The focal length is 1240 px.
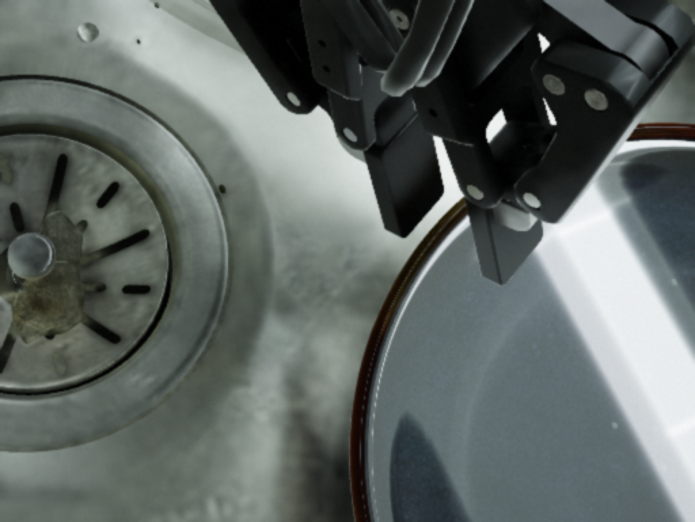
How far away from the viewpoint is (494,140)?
31.2cm

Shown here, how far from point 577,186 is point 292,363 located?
0.407 ft

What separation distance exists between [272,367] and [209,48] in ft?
0.36

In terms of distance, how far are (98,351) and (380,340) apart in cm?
8.9

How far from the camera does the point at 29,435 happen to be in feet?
1.15

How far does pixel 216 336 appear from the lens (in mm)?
371

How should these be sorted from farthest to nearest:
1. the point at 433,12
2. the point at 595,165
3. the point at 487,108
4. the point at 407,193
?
the point at 407,193, the point at 487,108, the point at 595,165, the point at 433,12

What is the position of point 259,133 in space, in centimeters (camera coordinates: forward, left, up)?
(39.4, 2.8, 4.0)

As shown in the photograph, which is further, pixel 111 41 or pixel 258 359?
pixel 111 41

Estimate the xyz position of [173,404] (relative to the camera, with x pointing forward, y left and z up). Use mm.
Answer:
(361, 51, -42)

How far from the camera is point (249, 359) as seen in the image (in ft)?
1.21

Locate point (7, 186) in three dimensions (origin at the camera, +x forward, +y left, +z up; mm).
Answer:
(388, 107, 23)

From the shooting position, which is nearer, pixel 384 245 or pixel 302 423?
pixel 302 423

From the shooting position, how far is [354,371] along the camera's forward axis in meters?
0.37

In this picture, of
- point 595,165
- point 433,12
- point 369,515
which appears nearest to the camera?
point 433,12

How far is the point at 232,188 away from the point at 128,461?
0.301 ft

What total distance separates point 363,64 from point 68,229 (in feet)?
0.43

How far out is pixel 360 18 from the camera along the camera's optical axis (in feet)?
0.66

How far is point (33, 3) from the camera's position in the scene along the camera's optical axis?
0.39 m

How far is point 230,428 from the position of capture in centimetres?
35.7

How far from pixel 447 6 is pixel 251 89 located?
9.47 inches

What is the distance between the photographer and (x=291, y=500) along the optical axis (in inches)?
13.86
